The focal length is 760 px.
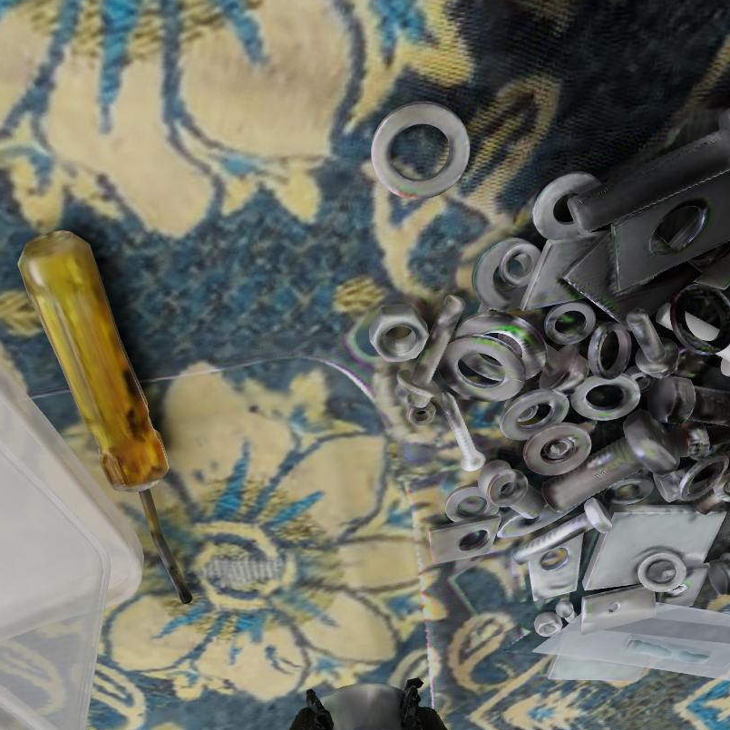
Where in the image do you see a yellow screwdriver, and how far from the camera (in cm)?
[81,345], 19.7 cm

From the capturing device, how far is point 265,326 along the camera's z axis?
21.6 cm

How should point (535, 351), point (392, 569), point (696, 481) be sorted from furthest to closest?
point (392, 569)
point (696, 481)
point (535, 351)

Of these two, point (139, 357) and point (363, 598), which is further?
point (363, 598)

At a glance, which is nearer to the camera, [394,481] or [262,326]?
[262,326]

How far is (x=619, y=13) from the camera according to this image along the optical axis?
0.565 ft

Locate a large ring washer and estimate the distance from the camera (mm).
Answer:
(420, 111), 181 mm

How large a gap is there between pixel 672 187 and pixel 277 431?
0.13m

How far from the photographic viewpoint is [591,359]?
0.21 m

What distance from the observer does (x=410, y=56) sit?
174 millimetres

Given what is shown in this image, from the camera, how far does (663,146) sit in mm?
191

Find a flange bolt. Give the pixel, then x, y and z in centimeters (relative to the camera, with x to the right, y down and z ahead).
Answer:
(654, 357), at (8.3, -0.2, 21.8)

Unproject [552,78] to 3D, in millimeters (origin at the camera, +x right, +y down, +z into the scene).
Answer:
(44, -67, 180)

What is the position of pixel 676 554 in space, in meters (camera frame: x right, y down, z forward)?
(0.112, 0.068, 0.273)

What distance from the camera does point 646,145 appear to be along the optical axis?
19.1cm

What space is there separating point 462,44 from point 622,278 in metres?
0.07

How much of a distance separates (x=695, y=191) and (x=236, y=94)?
0.374ft

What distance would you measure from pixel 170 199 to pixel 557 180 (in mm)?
98

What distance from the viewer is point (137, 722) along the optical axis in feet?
1.09

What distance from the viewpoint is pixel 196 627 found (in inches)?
11.64
